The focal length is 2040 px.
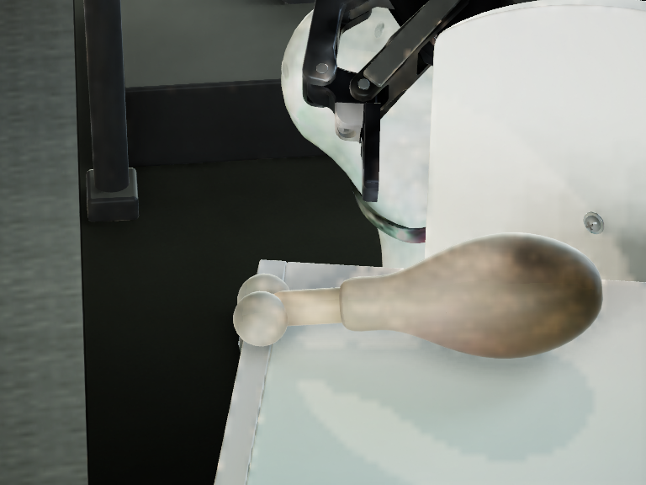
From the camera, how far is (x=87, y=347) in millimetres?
1760

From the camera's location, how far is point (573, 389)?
2.007 ft

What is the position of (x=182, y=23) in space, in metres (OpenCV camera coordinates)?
(-0.142, -0.221, 2.064)

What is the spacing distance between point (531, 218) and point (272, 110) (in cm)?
121.0

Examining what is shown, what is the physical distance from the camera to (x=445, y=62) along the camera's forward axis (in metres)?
0.783

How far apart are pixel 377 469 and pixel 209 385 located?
1.144m

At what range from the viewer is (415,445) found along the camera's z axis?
0.588 meters

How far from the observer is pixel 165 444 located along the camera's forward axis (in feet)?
5.419

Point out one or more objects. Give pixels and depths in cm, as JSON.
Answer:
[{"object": "brown toy", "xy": [462, 294], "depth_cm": 60.4}]

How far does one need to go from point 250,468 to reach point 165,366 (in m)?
1.165

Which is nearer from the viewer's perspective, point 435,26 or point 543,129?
point 543,129

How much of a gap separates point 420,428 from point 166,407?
1110 millimetres

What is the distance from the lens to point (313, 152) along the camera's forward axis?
201.6cm

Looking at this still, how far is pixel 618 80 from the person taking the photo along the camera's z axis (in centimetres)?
73.1

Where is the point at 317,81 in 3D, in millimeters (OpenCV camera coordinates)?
(-2, -68, 855)

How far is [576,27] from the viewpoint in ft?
2.406

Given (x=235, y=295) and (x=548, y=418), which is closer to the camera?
(x=548, y=418)

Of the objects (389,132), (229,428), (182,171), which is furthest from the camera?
(182,171)
